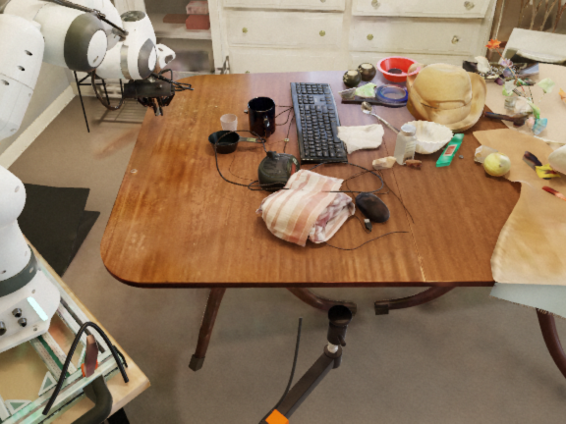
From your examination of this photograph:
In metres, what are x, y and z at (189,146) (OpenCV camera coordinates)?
(-0.287, -0.199, 1.541)

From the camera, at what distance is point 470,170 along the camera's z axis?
4.712ft

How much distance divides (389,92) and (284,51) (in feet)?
4.52

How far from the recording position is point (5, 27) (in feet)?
2.65

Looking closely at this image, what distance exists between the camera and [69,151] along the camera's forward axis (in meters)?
2.93

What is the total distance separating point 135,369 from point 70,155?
221.2 cm

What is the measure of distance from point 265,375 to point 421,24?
1969 millimetres

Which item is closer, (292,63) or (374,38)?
(374,38)

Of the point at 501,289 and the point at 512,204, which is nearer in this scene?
the point at 501,289

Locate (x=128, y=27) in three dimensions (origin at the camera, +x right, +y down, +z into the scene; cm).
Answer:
(-39.8, -47.4, 129.0)

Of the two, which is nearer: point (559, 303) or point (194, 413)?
point (559, 303)

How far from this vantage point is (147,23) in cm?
132.1

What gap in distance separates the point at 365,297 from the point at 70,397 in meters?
1.40

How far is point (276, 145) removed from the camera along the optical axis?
5.042 feet

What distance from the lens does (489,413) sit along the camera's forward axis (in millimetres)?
1756

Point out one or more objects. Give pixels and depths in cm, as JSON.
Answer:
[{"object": "striped cloth", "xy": [284, 218], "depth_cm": 120.4}, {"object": "black keyboard", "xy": [317, 143], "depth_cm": 149.8}, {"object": "black computer mouse", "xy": [376, 214], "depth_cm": 127.7}, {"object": "tan hat", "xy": [463, 93], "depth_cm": 156.4}, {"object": "green small pack", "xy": [445, 157], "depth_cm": 145.8}, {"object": "black mug", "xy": [264, 121], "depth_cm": 149.5}]

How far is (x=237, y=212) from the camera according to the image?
4.333ft

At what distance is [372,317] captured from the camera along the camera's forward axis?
6.717 ft
